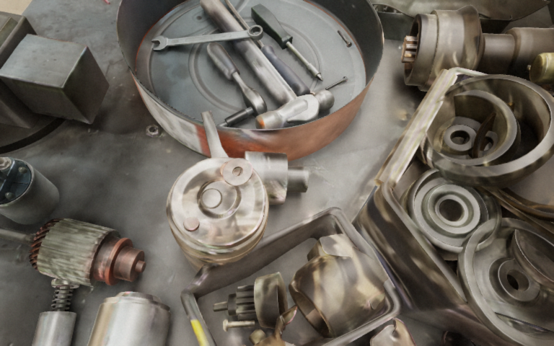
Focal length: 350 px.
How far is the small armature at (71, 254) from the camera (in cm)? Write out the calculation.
Actual size ≈ 5.4 cm
Endpoints: (65, 280), (79, 220)
Size in the image = sqrt((79 - 65)^2 + (280 - 220)^2) = 62 px
Distance from the camera = focal length * actual size / size in the image = 350 * 5.4 / 62 = 30.5 cm
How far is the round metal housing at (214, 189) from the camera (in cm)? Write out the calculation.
Actual size ≈ 7.6 cm
Endpoints: (167, 219), (252, 166)
Size in the image = sqrt((252 - 167)^2 + (219 - 166)^2) = 100 px
Distance from the camera = focal length * actual size / size in the image = 350 * 7.6 / 100 = 26.6 cm
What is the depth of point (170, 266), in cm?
35.3
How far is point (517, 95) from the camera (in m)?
0.282
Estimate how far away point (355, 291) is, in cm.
28.5
